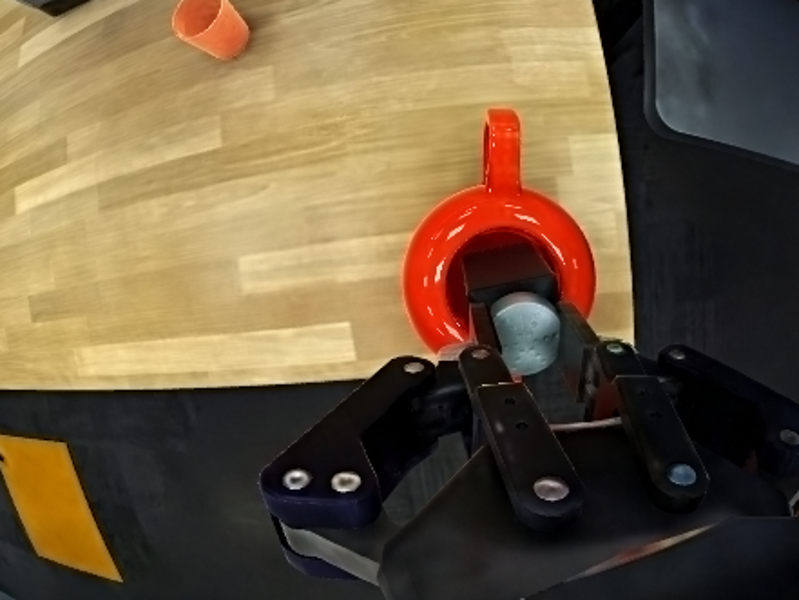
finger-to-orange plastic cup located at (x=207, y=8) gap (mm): 301
